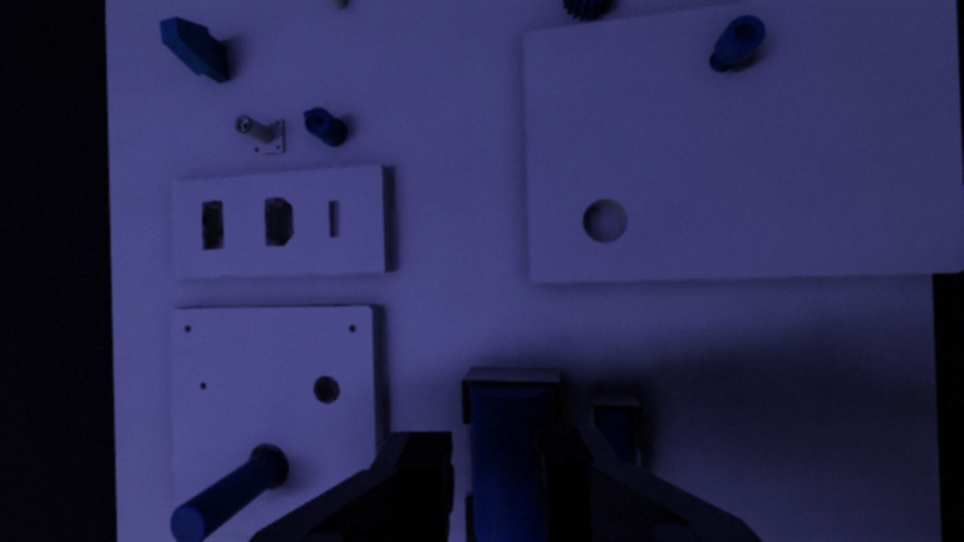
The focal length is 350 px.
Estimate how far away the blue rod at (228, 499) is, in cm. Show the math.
True size ≈ 1.5 cm
Opposite edges: (217, 481), (238, 513)
Size in pixels = √((238 − 217)² + (513 − 481)²) = 38 px
Depth = focal length × true size / size in pixels = 350 × 1.5 / 38 = 13.8 cm
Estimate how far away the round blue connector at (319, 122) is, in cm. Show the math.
True size ≈ 2.2 cm
Opposite edges: (303, 112), (344, 139)
Size in pixels = √((344 − 303)² + (139 − 112)²) = 49 px
Depth = focal length × true size / size in pixels = 350 × 2.2 / 49 = 15.7 cm
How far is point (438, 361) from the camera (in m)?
0.164
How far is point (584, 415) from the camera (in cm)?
15.3
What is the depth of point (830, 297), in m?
0.138
